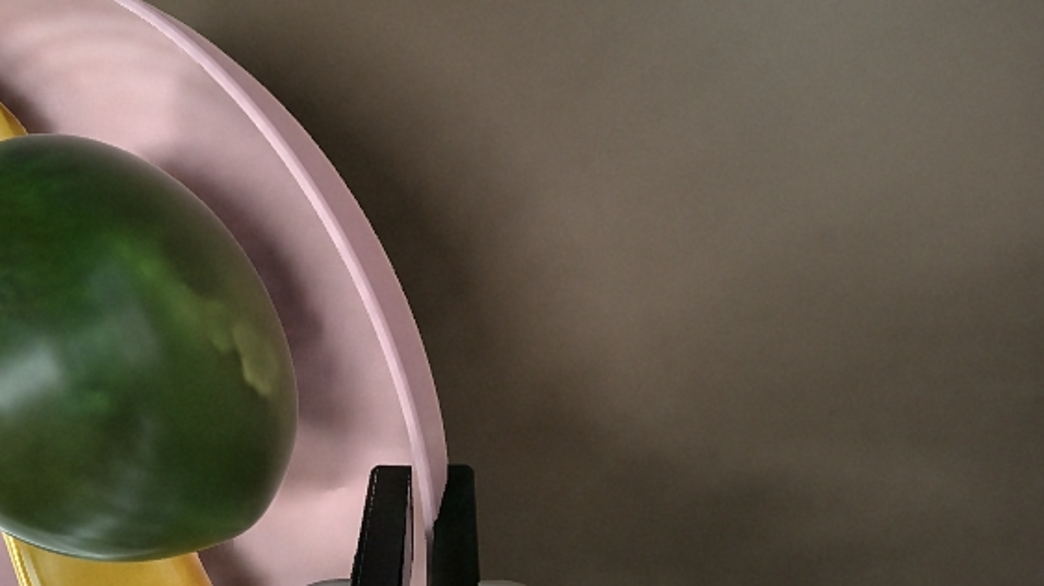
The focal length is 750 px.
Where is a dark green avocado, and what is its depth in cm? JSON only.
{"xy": [45, 275], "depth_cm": 11.5}
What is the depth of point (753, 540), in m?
0.165
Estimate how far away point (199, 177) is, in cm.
17.0
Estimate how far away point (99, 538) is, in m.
0.119
